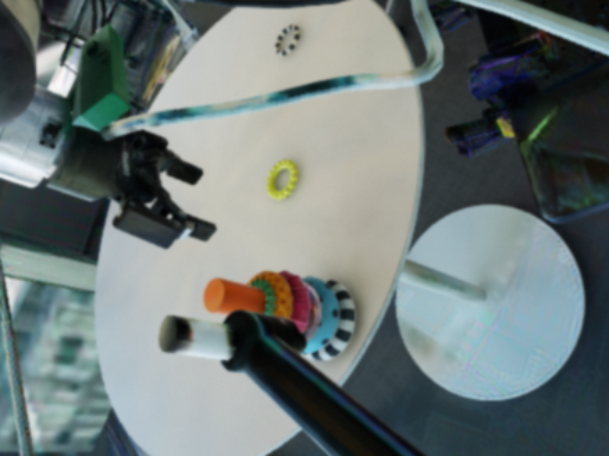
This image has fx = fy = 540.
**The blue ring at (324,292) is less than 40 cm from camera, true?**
No.

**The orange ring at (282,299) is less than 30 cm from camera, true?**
No.

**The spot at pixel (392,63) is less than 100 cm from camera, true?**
Yes.

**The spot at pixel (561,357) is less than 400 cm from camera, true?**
Yes.

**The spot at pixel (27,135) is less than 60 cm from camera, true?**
Yes.

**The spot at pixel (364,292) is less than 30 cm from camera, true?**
No.

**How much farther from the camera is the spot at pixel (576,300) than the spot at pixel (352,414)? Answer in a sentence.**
The distance from the camera to the spot at pixel (576,300) exceeds that to the spot at pixel (352,414) by 132 cm.

